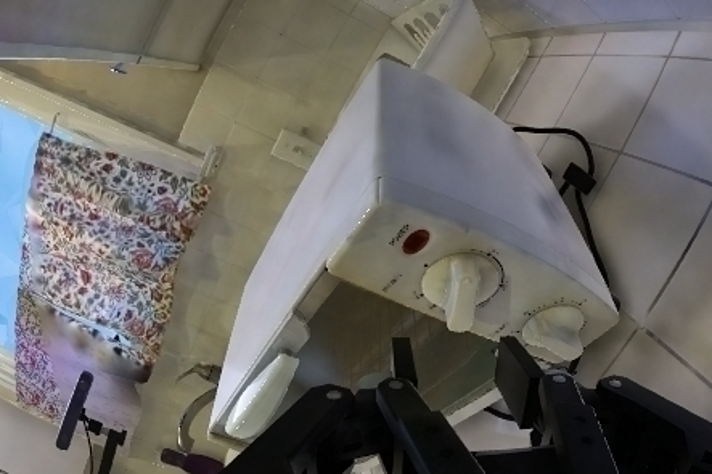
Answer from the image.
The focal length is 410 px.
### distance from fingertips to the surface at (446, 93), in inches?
Approx. 9.4 in

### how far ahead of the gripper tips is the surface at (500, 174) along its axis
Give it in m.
Approx. 0.102 m

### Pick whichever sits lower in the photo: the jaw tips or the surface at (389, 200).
The jaw tips

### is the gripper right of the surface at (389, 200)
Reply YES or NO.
YES

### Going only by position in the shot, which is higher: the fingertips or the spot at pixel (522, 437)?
The fingertips

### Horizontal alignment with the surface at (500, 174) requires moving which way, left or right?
Right

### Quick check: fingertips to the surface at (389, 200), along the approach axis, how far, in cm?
Approx. 2.2 cm

